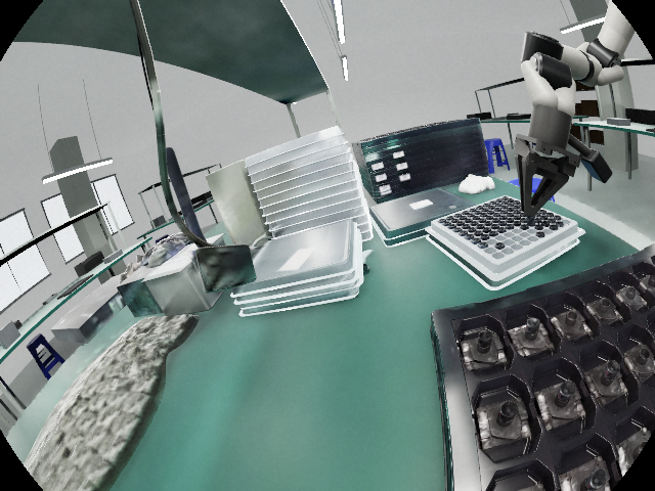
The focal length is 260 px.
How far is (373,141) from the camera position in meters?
0.695

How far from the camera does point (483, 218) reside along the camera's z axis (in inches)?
15.29

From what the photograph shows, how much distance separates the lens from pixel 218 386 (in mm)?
276

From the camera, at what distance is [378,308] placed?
33.6cm

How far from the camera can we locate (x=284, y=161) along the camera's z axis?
501mm

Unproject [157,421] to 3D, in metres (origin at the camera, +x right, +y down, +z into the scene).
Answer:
(-0.219, 0.227, 0.227)

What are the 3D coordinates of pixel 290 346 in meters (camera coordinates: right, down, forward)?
(-0.049, 0.131, 0.318)

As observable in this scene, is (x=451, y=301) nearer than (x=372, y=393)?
No

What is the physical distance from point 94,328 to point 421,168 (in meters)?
1.104

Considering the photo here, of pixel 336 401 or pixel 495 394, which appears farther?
pixel 336 401

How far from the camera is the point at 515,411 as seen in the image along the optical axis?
122 millimetres

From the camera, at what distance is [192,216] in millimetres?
461

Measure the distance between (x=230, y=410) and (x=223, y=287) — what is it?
0.150 m

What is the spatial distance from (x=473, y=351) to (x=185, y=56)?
0.900 m

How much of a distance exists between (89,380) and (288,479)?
0.447 m

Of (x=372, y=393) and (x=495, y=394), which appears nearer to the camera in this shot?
(x=495, y=394)

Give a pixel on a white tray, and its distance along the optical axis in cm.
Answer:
(529, 251), 27.2 cm

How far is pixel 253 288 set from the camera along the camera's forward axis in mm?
395
